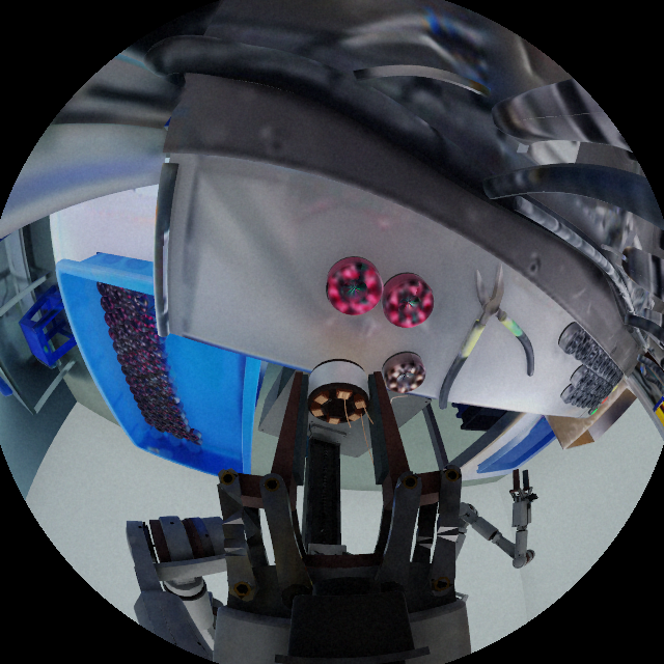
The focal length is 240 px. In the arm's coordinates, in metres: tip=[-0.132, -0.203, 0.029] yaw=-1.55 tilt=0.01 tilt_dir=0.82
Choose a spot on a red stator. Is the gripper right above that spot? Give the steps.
Red stator: pixel (416, 298)
Spot straight below the gripper: (337, 336)
Error right in the image ≈ 0.052 m
Error up in the image ≈ 0.039 m
Image right, in the arm's axes = (cos(yaw), sin(yaw)) = (cos(-1.55), sin(-1.55)) = (0.021, -1.000)
Image up, in the arm's axes = (-sin(yaw), cos(yaw)) = (1.000, 0.021)
Move = error right × image right + error up × image up = 0.052 × (0.021, -1.000) + 0.039 × (1.000, 0.021) = (0.040, -0.051) m
New position = tip + move = (-0.132, -0.203) + (0.040, -0.051) = (-0.092, -0.254) m
Distance to move = √(0.040² + (-0.051)²) = 0.065 m
Lined up (within 0.02 m)? 0.065 ≥ 0.02, so no
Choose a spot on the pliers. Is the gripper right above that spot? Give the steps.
Pliers: pixel (490, 308)
Spot straight below the gripper: (337, 336)
Error right in the image ≈ 0.118 m
Error up in the image ≈ 0.031 m
Image right, in the arm's axes = (cos(yaw), sin(yaw)) = (cos(-1.55), sin(-1.55)) = (0.021, -1.000)
Image up, in the arm's axes = (-sin(yaw), cos(yaw)) = (1.000, 0.021)
Move = error right × image right + error up × image up = 0.118 × (0.021, -1.000) + 0.031 × (1.000, 0.021) = (0.033, -0.117) m
New position = tip + move = (-0.132, -0.203) + (0.033, -0.117) = (-0.099, -0.320) m
Distance to move = √(0.033² + (-0.117)²) = 0.122 m
Lined up (within 0.02 m)? 0.122 ≥ 0.02, so no
